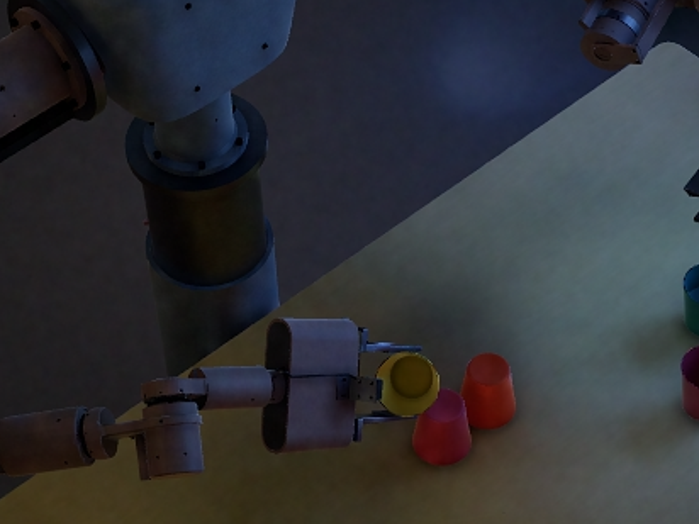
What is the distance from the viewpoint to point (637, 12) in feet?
7.577

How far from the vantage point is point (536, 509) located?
2.270 meters

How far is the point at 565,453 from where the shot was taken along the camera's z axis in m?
2.323

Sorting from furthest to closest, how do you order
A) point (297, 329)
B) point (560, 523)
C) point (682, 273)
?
point (682, 273), point (560, 523), point (297, 329)

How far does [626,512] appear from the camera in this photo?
89.11 inches

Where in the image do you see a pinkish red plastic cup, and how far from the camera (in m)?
(436, 438), 2.281 m

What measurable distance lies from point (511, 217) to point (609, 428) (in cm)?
38.0

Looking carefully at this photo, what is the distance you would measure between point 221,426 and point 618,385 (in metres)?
0.523

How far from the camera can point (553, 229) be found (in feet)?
8.427

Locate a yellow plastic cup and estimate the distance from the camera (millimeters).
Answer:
(408,380), 2189 millimeters

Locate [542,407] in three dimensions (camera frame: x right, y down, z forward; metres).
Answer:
(0.250, 0.190, 2.370)

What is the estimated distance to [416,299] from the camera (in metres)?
2.493

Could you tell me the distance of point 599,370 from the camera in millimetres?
2407

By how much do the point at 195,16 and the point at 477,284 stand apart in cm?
65.6

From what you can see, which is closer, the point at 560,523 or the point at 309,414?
the point at 309,414

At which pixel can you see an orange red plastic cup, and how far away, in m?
(492,392), 2.303 m

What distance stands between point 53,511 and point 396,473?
0.438 meters

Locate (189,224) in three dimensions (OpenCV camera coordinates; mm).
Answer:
(-208, -48, 2348)

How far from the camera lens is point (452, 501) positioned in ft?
7.482

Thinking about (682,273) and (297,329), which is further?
(682,273)
